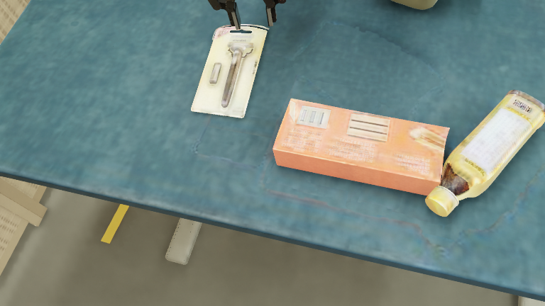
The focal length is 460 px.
Before I do anything, I need to know how wide the orange red box is. In millimeters, please. Number only. -> 97
What's the end-to-end length of the orange red box? In millimeters, please. Number only. -> 226
Please determine how far apart the razor seen at 237,81 and the yellow bottle seen at 490,146 are. In millimeters, please. Number only. -> 401
What depth does the camera see the orange red box at? In millimeters, please. Number only. -> 635
